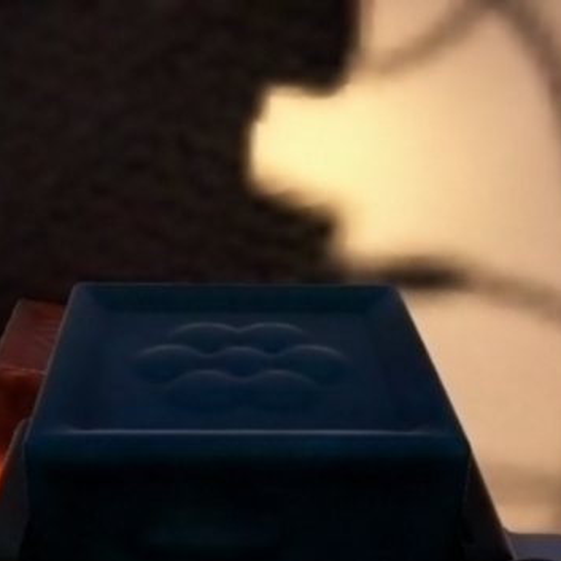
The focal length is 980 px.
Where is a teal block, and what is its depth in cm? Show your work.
Pixel: (277, 485)
Edge pixels: (30, 522), (460, 522)
Size in pixels = 460 - 30 = 430 px
Real size ~ 5.3 cm
Distance from the camera = focal length * real size / size in pixels = 980 * 5.3 / 430 = 12.1 cm
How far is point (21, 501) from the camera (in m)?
0.126
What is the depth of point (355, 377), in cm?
13.7
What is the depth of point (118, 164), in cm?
29.5
